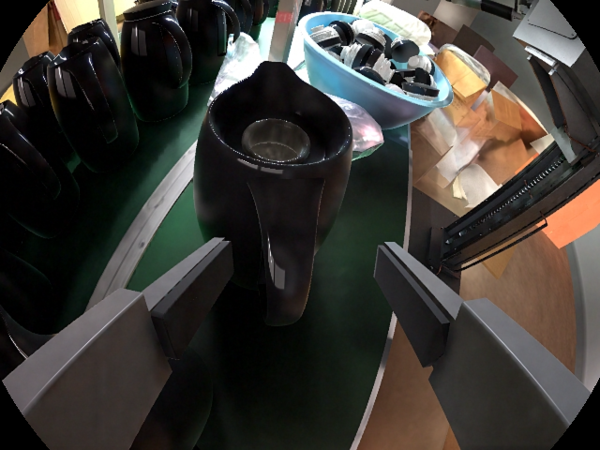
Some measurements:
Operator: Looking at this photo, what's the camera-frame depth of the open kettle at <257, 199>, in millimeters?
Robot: 97 millimeters
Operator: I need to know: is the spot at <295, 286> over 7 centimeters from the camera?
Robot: yep
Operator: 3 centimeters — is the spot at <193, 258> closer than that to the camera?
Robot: nope
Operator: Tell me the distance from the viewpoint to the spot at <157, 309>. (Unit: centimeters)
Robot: 3.6 centimeters
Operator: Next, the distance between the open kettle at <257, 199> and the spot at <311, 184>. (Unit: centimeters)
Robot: 2.5 centimeters
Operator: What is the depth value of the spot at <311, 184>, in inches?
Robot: 4.0 inches
